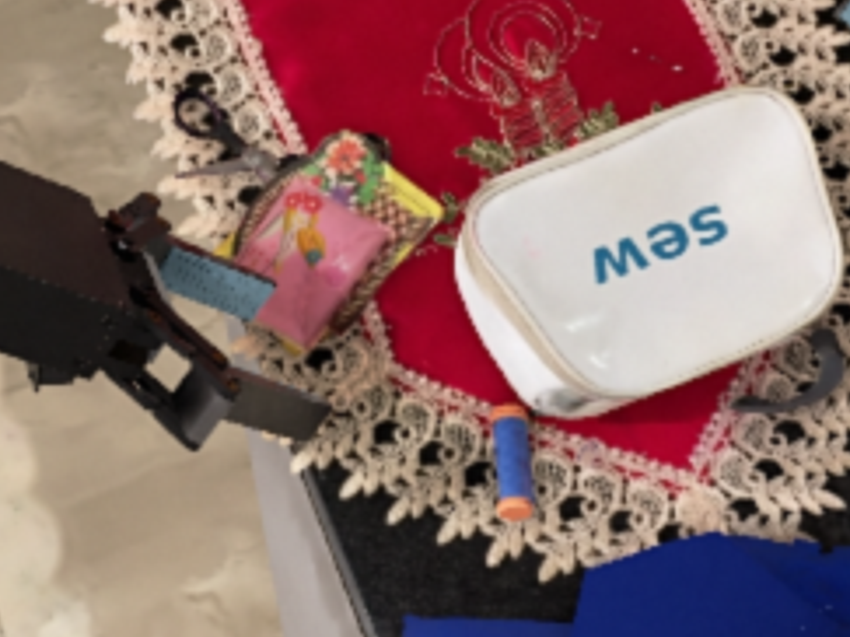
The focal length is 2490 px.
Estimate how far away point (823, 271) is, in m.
1.303
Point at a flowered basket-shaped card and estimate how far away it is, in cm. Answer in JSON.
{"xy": [362, 176], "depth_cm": 136.1}
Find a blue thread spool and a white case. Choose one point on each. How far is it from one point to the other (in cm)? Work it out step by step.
Blue thread spool: at (512, 456), depth ≈ 128.1 cm
White case: at (599, 257), depth ≈ 128.7 cm
Difference in the image plane ≈ 11.2 cm
Depth difference = 128.7 − 128.1 = 0.6 cm
Total distance = √(difference in the image plane² + depth difference²) = √(11.2² + 0.6²) = 11.2 cm
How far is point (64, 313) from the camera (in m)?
1.060
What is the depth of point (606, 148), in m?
1.305
